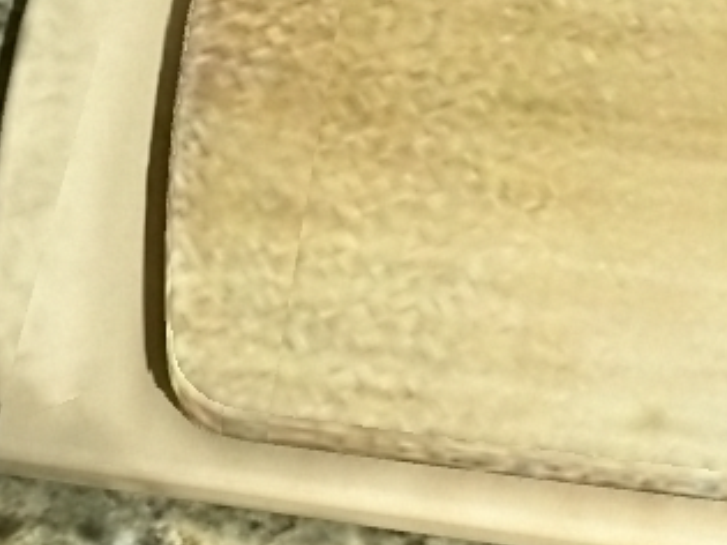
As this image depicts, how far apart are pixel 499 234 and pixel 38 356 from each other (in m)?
0.119

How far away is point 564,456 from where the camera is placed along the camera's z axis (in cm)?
45.9

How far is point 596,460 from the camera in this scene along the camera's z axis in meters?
0.459

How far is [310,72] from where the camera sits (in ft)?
1.685

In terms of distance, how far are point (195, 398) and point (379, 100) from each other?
100 millimetres

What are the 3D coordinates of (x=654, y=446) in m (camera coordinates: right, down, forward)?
(0.070, 0.042, 0.459)

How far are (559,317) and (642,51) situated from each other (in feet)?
0.298

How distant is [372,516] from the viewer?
0.472 meters

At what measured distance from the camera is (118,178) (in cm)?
51.3

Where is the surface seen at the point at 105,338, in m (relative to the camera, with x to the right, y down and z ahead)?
(-0.065, 0.016, 0.487)

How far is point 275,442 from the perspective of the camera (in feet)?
1.537

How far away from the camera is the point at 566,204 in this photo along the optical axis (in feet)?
1.627

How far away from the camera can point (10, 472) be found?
1.565 ft

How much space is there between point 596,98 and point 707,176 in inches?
1.47

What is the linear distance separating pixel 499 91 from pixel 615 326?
0.254 feet

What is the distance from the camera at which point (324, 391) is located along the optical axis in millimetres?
462

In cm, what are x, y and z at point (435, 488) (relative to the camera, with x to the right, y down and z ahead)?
(1.8, 5.3, 47.0)
